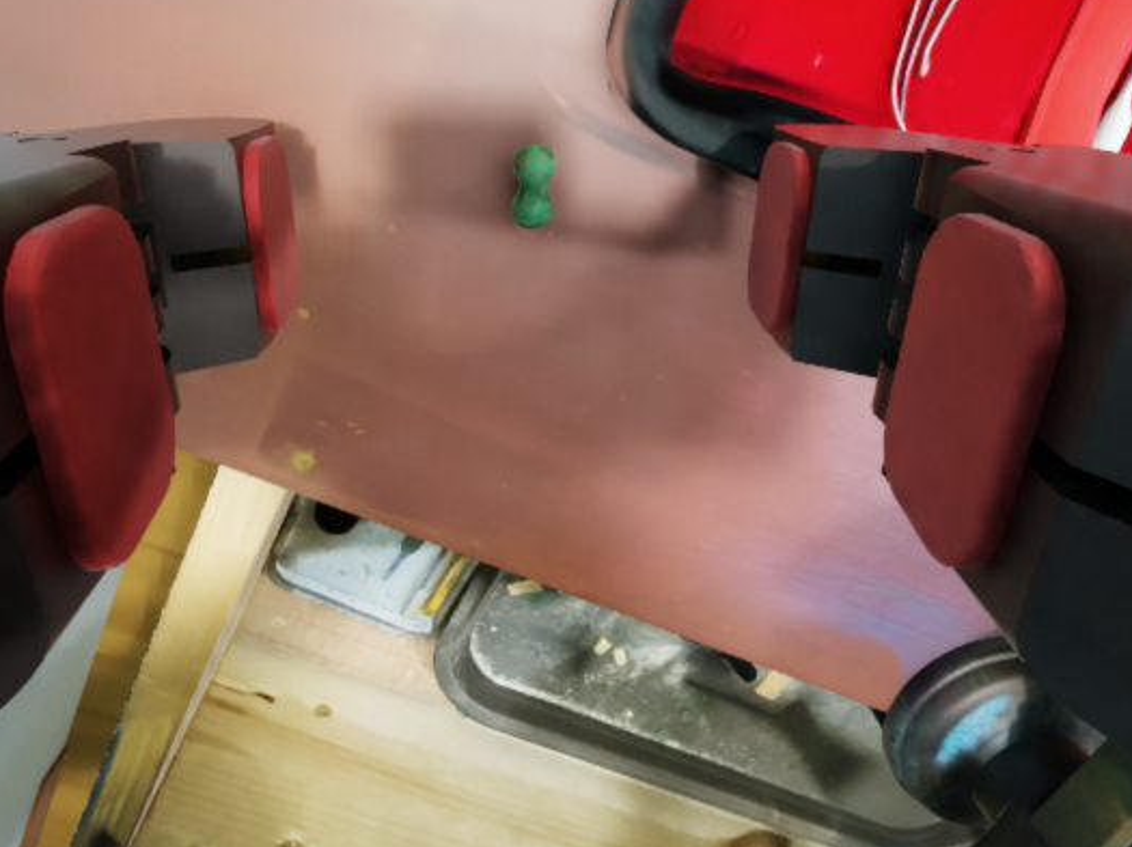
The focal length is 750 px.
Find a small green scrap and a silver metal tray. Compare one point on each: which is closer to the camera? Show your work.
Small green scrap: pixel (531, 205), depth ≈ 18.3 cm
Silver metal tray: pixel (354, 587), depth ≈ 46.3 cm
Compare the depths: 18.3 < 46.3
Answer: small green scrap
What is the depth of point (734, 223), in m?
0.195
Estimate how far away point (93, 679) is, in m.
1.338
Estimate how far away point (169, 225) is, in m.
0.120
